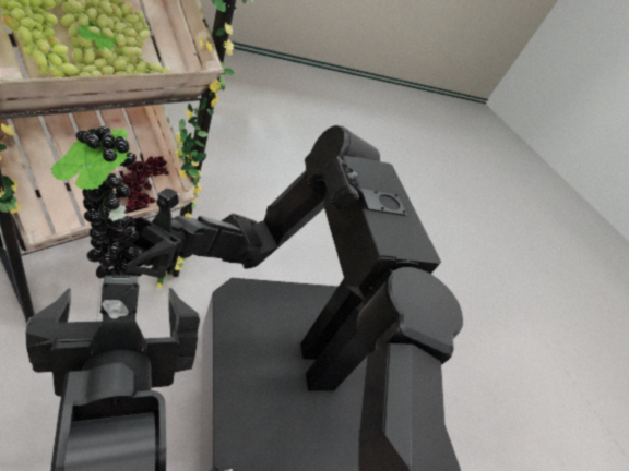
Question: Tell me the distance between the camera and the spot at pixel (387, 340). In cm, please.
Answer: approximately 53 cm

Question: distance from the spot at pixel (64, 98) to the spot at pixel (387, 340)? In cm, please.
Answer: approximately 73 cm

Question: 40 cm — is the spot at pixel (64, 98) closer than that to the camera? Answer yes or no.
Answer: no

